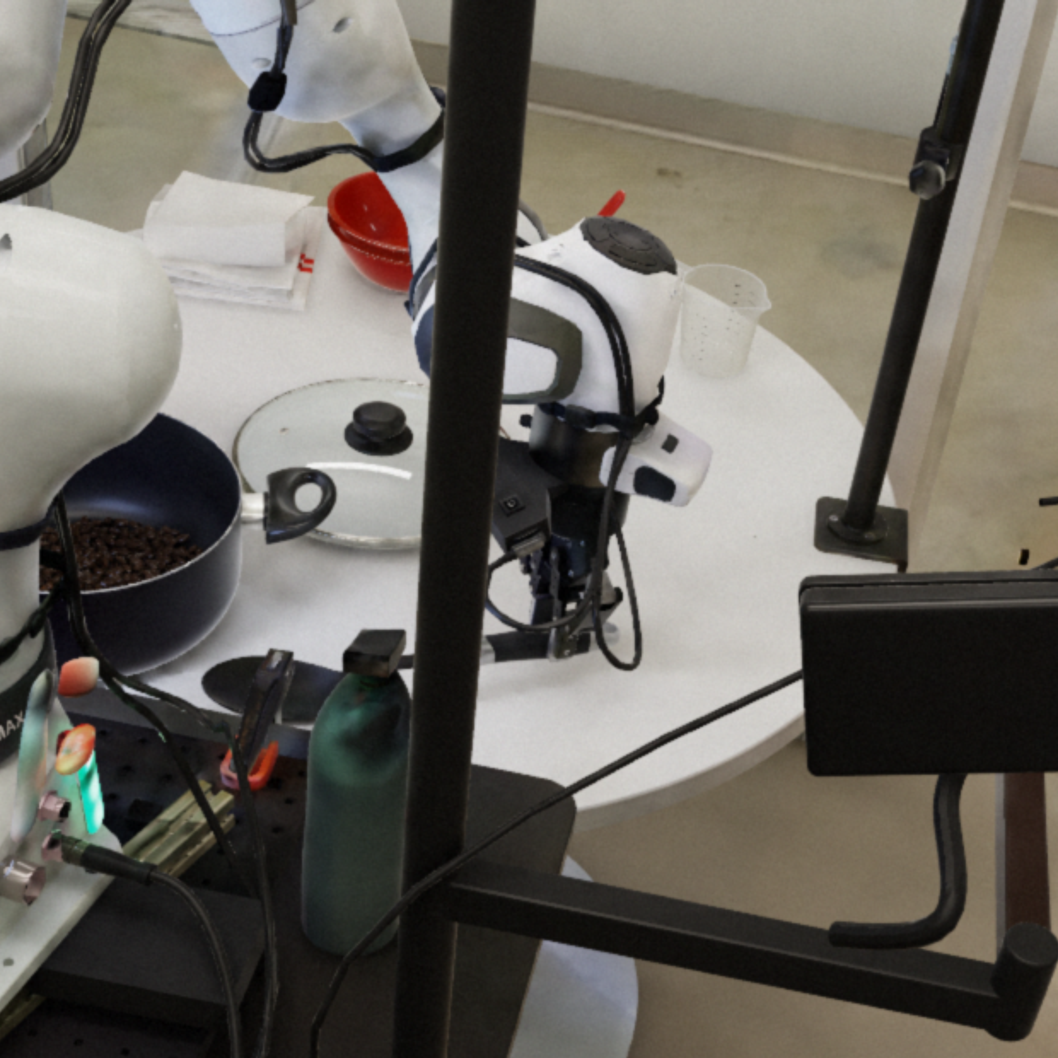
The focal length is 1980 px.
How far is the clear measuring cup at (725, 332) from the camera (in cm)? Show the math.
True size ≈ 11.1 cm
Edges: (722, 264), (727, 377)
Size in the image = √((727 − 722)² + (377 − 264)²) = 113 px
Depth = focal length × true size ÷ size in the image = 1980 × 11.1 ÷ 113 = 194.5 cm
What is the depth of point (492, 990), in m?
1.145
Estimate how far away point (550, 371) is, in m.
1.325
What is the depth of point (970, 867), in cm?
251.7
